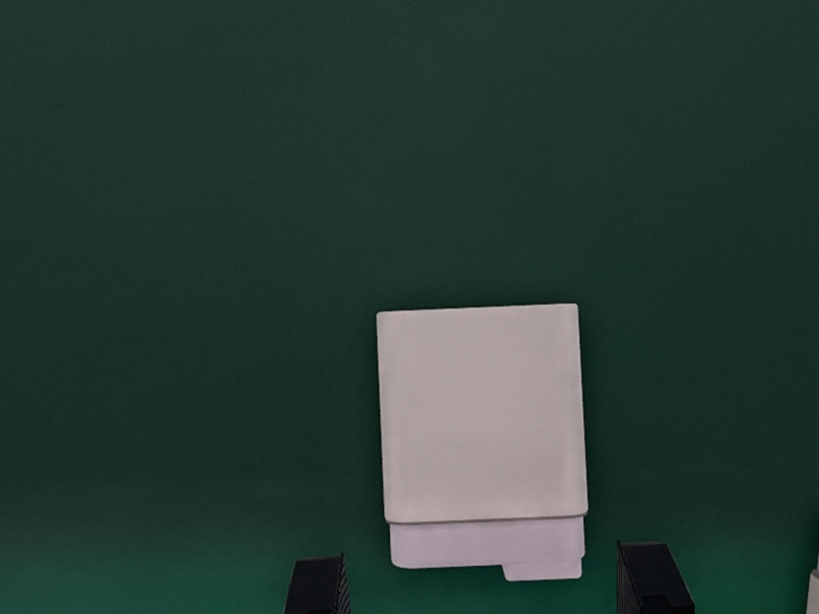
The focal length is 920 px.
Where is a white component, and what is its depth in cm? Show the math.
Pixel: (506, 466)
Edge pixels: (477, 307), (488, 564)
Apparent size = sqrt((488 - 477)^2 + (564 - 307)^2) = 257 px
True size ≈ 5.0 cm
Distance = focal length * true size / apparent size = 920 * 5.0 / 257 = 17.9 cm
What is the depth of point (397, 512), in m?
0.178
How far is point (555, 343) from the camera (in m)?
0.179
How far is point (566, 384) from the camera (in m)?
0.179
